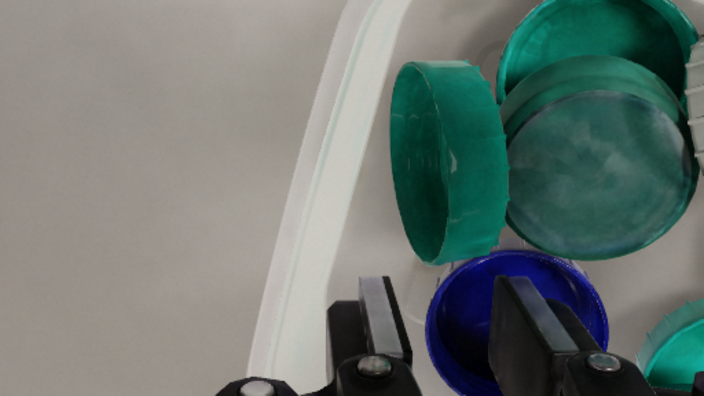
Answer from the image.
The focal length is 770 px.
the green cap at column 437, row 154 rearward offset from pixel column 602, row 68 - 1.3 inches
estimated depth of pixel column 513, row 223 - 6.0 inches
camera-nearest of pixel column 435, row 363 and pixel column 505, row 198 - pixel column 505, row 198
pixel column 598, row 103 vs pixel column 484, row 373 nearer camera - pixel column 598, row 103
